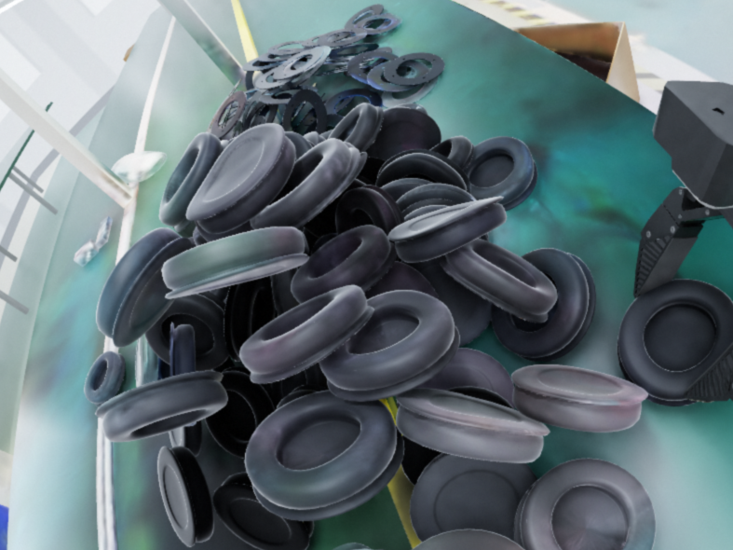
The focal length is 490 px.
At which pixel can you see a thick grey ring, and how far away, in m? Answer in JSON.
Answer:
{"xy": [95, 391], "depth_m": 0.682}

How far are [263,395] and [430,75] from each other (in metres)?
0.521

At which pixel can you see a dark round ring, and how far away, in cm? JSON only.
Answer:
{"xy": [323, 439], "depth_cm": 29.0}

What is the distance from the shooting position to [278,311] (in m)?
0.424

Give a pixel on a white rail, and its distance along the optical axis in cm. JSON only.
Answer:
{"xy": [104, 514], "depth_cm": 55.8}

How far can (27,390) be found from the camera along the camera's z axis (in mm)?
909

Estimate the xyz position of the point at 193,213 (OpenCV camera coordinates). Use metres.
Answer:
(-0.122, -0.044, 0.331)

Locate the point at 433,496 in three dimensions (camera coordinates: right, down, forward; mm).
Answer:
(45, 153, 315)

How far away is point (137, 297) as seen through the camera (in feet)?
0.964

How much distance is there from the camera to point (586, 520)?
0.267 m

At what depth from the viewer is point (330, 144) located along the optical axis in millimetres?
339

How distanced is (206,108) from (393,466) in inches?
44.61

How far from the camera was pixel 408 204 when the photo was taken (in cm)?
44.6

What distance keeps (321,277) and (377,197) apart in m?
0.104

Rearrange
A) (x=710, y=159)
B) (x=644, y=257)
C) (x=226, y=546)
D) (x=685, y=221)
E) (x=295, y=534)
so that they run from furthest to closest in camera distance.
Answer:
(x=226, y=546)
(x=295, y=534)
(x=644, y=257)
(x=685, y=221)
(x=710, y=159)

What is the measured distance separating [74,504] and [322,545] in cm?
48.1

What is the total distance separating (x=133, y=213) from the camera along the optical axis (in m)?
1.032

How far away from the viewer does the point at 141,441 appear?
1.976 ft

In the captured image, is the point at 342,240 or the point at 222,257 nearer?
the point at 222,257

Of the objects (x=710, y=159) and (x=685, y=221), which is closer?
(x=710, y=159)
